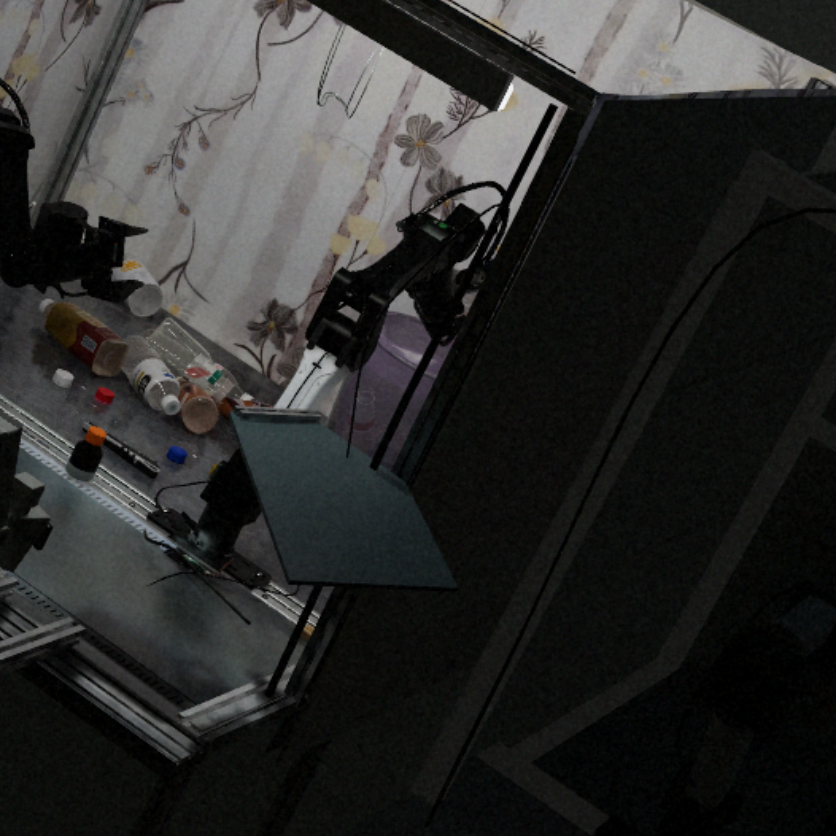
Operator: Can I get the width of the plastic bottle at column 67, row 317 in metres?
Robot: 0.07 metres
Operator: The plastic bottle at column 67, row 317 is how far from the camera in metres?
Robot: 4.19 metres
Operator: distance camera the clear plastic bottle at column 151, row 366
Give it in metres.
Robot: 4.15 metres
Operator: If you measured straight from the plastic bottle at column 67, row 317 to the clear plastic bottle at column 151, row 366 with a ruler, what would you get in metres?
Robot: 0.17 metres
